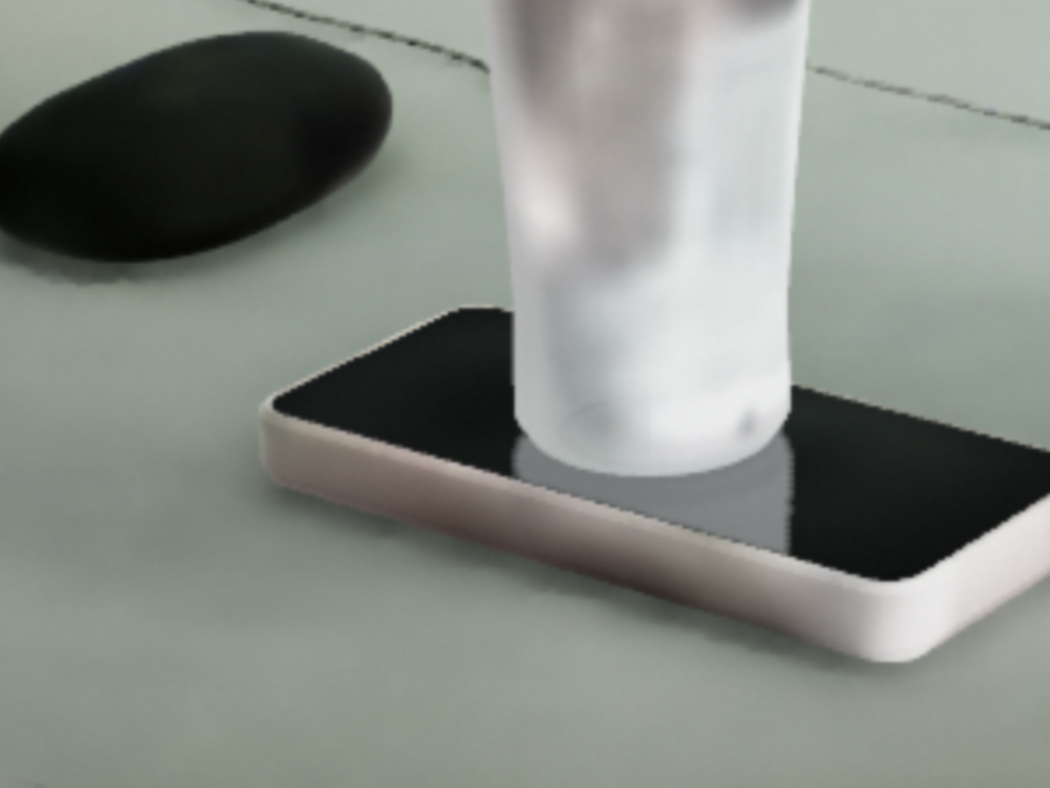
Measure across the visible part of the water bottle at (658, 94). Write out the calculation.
Real size ≈ 6.0 cm
Endpoints: (493, 94), (800, 94)
Apparent size = 800 − 493 = 307 px
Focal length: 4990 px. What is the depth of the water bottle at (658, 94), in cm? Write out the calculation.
Depth = focal length × real size / apparent size = 4990 × 6.0 / 307 = 97.5 cm
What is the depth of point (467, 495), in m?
0.994
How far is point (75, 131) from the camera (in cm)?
115.5
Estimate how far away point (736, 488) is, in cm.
98.4
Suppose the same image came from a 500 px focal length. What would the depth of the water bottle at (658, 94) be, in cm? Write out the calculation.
Depth = focal length × real size / apparent size = 500 × 6.0 / 307 = 9.8 cm
